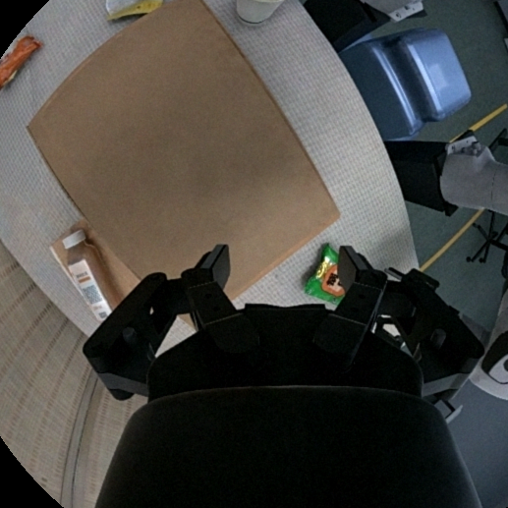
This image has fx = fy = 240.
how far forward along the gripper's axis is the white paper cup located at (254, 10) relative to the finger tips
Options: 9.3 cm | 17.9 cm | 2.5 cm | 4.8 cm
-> 17.9 cm
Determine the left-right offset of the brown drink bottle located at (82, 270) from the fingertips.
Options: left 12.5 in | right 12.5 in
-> left 12.5 in
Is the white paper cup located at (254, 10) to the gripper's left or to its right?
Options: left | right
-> left
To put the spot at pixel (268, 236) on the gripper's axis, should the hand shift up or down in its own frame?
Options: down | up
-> down
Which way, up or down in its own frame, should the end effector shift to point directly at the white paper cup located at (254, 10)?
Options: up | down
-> up
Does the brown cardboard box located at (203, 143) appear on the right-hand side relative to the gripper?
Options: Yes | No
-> No
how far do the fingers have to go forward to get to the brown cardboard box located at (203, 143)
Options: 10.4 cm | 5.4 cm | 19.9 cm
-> 10.4 cm
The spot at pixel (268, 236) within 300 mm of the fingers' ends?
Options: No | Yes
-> Yes
